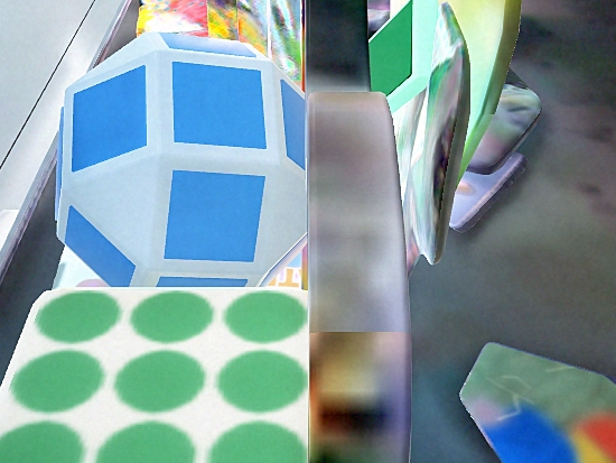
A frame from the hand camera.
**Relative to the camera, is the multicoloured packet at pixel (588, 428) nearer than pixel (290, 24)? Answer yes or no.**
Yes.

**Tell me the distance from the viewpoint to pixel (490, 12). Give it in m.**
0.217 metres.

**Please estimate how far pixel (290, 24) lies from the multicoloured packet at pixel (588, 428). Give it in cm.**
27.6 centimetres.

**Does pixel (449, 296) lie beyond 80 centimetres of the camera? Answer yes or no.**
No.

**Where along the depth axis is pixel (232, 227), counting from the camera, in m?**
0.123 metres.

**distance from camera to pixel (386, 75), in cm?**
24.8 centimetres.

